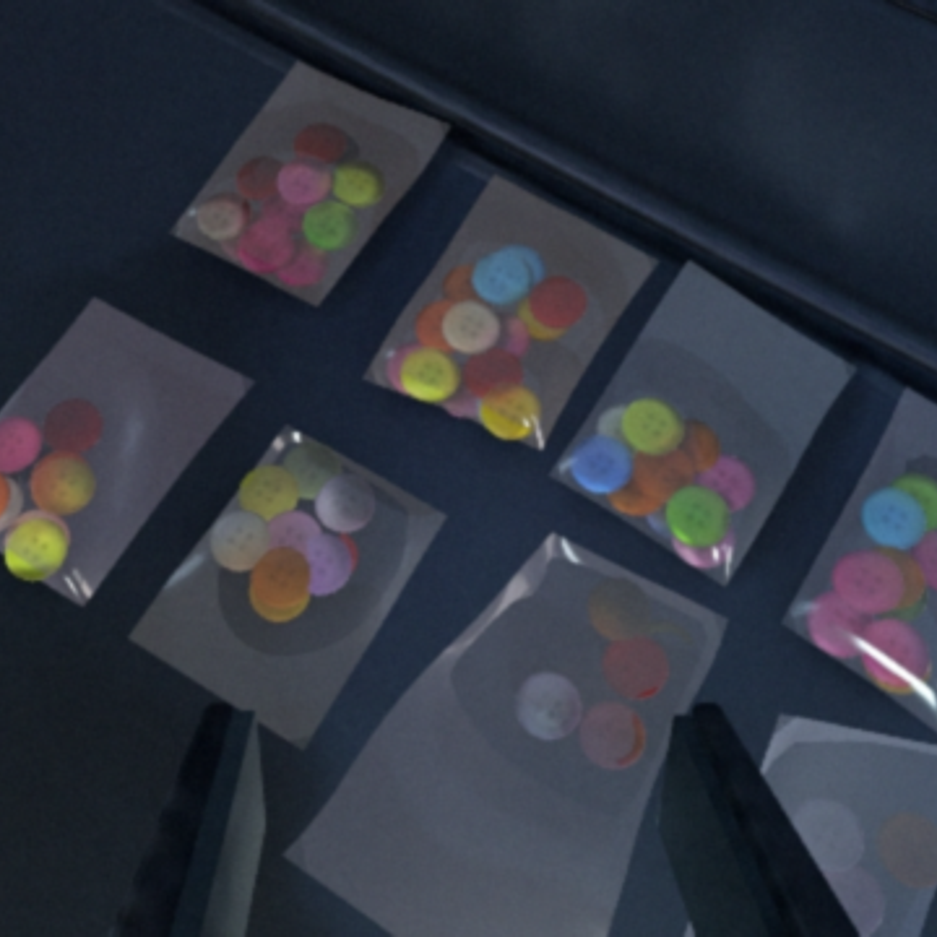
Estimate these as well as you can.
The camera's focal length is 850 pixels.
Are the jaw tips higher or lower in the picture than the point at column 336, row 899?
higher
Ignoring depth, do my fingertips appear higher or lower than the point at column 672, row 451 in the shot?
lower
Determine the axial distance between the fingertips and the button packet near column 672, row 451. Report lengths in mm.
96 mm
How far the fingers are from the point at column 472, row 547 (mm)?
91 mm
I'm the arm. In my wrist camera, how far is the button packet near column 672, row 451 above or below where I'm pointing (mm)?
9 mm up
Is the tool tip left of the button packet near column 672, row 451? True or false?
true
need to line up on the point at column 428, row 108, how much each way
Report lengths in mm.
1 mm left and 85 mm up
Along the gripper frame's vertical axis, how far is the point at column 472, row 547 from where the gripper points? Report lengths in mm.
14 mm down
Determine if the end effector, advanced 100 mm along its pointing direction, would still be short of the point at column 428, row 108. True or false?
true
